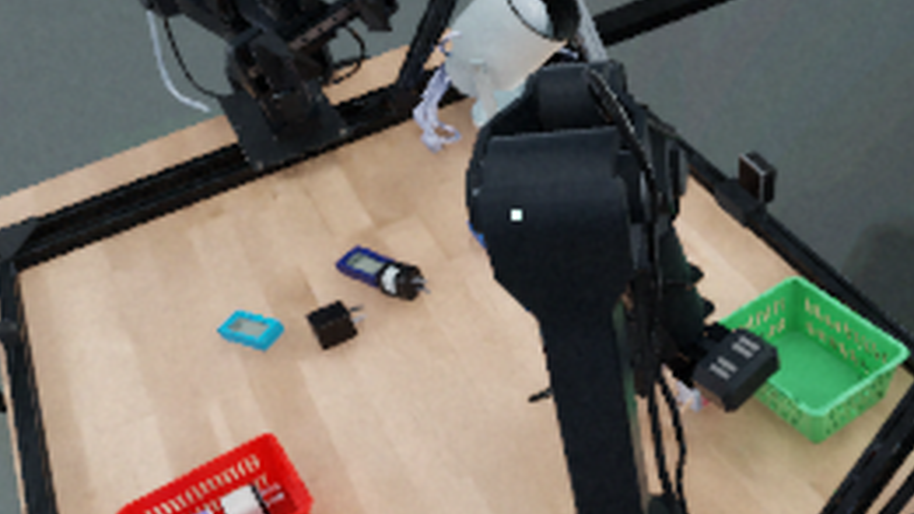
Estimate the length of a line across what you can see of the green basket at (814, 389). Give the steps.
Real size ≈ 14.8 cm
Edges: (734, 311), (875, 404)
Size in pixels = √((875 − 734)² + (404 − 311)²) = 169 px
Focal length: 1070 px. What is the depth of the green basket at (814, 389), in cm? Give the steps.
Distance from the camera = focal length × real size ÷ size in pixels = 1070 × 14.8 ÷ 169 = 93.7 cm
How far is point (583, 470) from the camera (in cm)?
58.6
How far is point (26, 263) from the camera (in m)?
1.25
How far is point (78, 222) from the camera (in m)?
1.30
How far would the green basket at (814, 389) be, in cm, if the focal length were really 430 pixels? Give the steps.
Distance from the camera = focal length × real size ÷ size in pixels = 430 × 14.8 ÷ 169 = 37.7 cm
